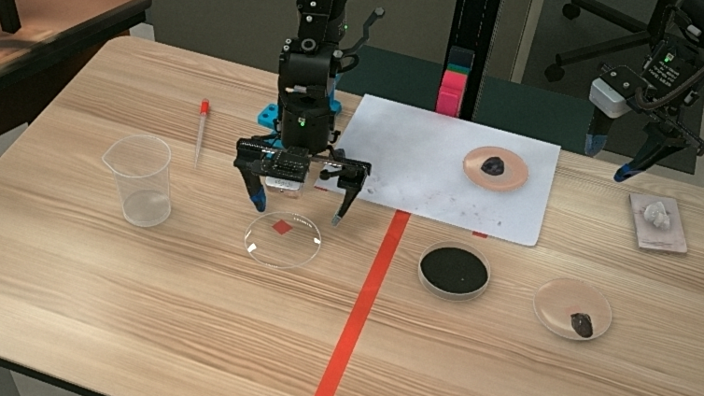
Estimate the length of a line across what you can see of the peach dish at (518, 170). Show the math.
Actual size ≈ 9.2 cm
Opposite edges: (462, 169), (528, 169)
Apparent size = 528 - 462 = 66 px
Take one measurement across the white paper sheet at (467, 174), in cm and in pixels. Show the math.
Actual size ≈ 29.8 cm
Opposite edges: (339, 140), (548, 197)
Apparent size = √((548 - 339)² + (197 - 140)²) = 217 px
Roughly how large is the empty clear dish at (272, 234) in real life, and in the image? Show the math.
Actual size ≈ 9.6 cm
Opposite edges: (244, 240), (320, 240)
Apparent size = 320 - 244 = 76 px
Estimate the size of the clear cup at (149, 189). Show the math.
Actual size ≈ 11.3 cm
Opposite edges: (129, 136), (162, 221)
Apparent size = √((162 - 129)² + (221 - 136)²) = 91 px
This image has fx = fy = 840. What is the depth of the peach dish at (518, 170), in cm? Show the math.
Distance = focal length × actual size / apparent size = 840 × 9.2 / 66 = 117.1 cm
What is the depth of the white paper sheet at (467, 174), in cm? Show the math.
Distance = focal length × actual size / apparent size = 840 × 29.8 / 217 = 115.4 cm
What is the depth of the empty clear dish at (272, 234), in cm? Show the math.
Distance = focal length × actual size / apparent size = 840 × 9.6 / 76 = 106.1 cm
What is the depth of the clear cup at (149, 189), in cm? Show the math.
Distance = focal length × actual size / apparent size = 840 × 11.3 / 91 = 104.3 cm
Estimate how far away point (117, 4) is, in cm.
136.1
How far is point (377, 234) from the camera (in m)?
1.081
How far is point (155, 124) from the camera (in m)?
1.200
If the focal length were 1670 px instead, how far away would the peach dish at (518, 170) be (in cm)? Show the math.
Distance = focal length × actual size / apparent size = 1670 × 9.2 / 66 = 232.8 cm
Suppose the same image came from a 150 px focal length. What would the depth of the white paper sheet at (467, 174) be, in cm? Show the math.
Distance = focal length × actual size / apparent size = 150 × 29.8 / 217 = 20.6 cm
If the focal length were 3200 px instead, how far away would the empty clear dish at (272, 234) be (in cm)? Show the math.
Distance = focal length × actual size / apparent size = 3200 × 9.6 / 76 = 404.2 cm
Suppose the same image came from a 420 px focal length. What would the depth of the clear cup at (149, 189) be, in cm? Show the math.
Distance = focal length × actual size / apparent size = 420 × 11.3 / 91 = 52.2 cm
